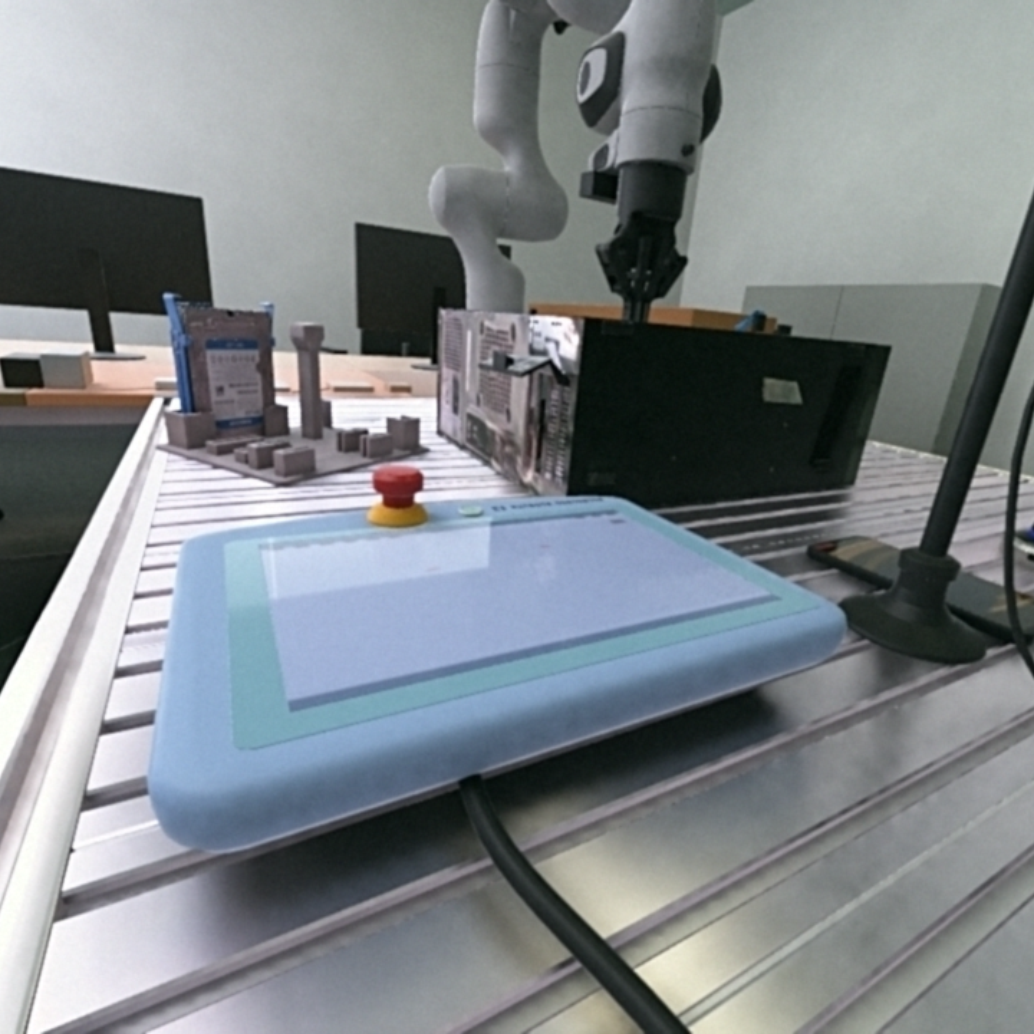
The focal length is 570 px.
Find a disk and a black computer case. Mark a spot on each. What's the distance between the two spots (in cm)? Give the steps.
Disk: at (229, 355), depth ≈ 63.5 cm
Black computer case: at (667, 378), depth ≈ 52.6 cm
Gap in the image plane ≈ 46.9 cm
Depth gap = 63.5 − 52.6 = 10.9 cm
Distance = √(gap in the image plane² + depth gap²) = √(46.9² + 10.9²) = 48.1 cm
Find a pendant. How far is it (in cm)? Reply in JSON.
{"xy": [335, 635], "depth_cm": 21.9}
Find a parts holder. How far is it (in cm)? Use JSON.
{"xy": [256, 460], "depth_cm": 55.8}
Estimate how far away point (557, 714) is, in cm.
19.3
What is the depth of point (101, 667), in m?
0.26
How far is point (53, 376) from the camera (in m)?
1.13
